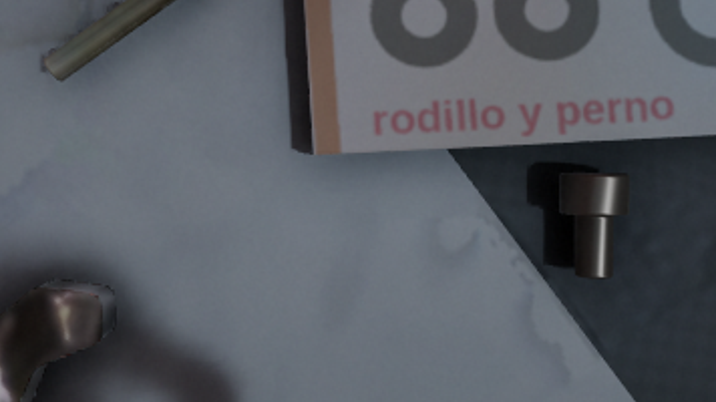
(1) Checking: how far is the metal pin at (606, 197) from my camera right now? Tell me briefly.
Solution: It's 147 millimeters away.
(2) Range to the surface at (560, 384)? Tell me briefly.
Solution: About 162 millimeters.
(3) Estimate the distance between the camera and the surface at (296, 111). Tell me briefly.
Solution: 158 millimeters.
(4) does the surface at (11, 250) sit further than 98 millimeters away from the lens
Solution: Yes.
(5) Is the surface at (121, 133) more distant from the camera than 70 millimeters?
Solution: Yes.
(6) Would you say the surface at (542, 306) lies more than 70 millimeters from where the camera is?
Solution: Yes.
